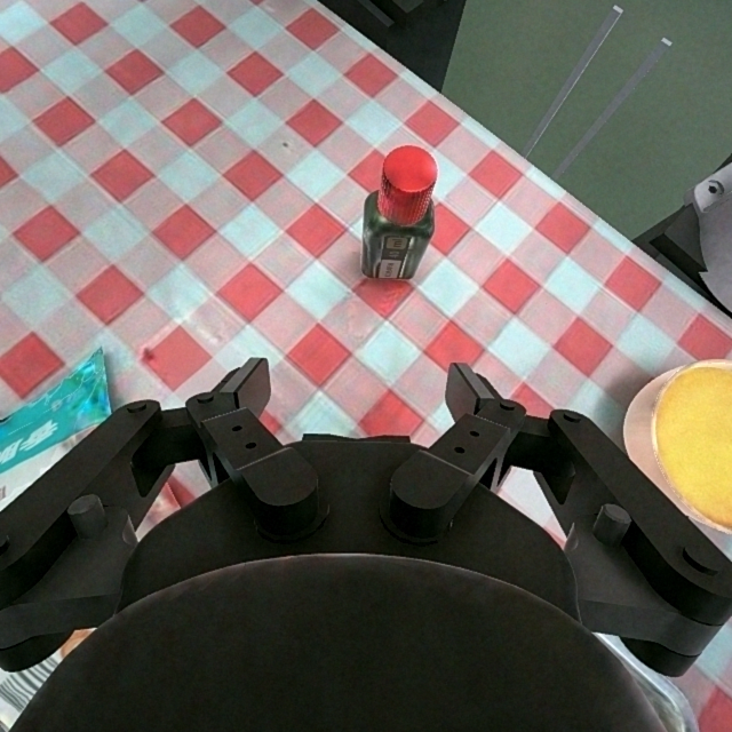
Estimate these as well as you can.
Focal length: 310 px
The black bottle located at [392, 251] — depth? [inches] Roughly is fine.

approximately 9 inches

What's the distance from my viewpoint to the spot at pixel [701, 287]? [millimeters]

approximately 291 millimeters

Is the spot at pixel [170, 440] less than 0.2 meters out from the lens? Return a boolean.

true

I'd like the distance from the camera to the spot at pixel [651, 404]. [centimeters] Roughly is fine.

approximately 22 centimeters

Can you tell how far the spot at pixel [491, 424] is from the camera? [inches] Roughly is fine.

approximately 3 inches

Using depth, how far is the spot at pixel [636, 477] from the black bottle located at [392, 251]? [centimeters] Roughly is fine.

approximately 19 centimeters

